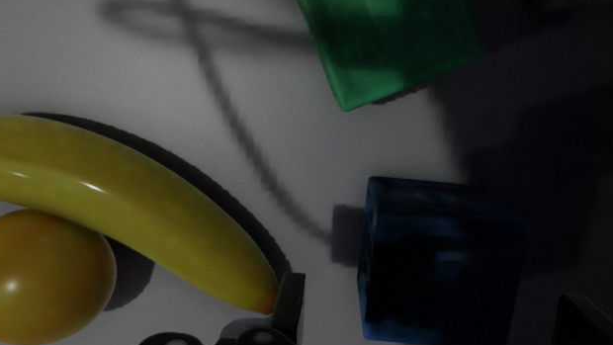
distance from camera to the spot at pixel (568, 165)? The spot at pixel (568, 165) sits 22.7 centimeters from the camera.
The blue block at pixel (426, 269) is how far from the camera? Relative to the camera, the blue block at pixel (426, 269) sits at a depth of 18.4 centimeters.
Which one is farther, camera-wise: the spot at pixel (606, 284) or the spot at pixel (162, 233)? Between the spot at pixel (606, 284) and the spot at pixel (162, 233), the greater distance from the camera belongs to the spot at pixel (606, 284).
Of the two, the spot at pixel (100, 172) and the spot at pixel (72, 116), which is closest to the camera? From the camera's viewpoint, the closer of the spot at pixel (100, 172) and the spot at pixel (72, 116) is the spot at pixel (100, 172).
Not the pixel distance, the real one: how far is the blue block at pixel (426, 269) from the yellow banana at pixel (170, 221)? Straight-line distance, the blue block at pixel (426, 269) to the yellow banana at pixel (170, 221): 10.5 centimeters.
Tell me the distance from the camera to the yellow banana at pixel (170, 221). In camera coordinates, the yellow banana at pixel (170, 221) has a depth of 20.2 centimeters.
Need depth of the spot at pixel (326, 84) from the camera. The spot at pixel (326, 84) is at a depth of 22.3 centimeters.
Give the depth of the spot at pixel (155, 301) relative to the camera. The picture puts the spot at pixel (155, 301) at a depth of 24.7 centimeters.
